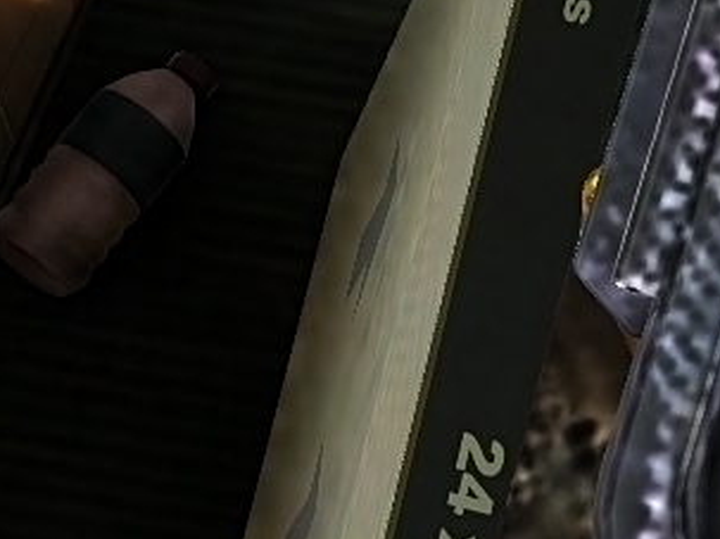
The scene depth at the surface at (200,331) is 1.6 meters.
The Euclidean distance from the bottle located at (51,219) to the surface at (500,281) measures 0.7 meters.
The depth of the bottle located at (51,219) is 1.6 meters.
The photo places the surface at (436,29) at a depth of 1.2 meters.
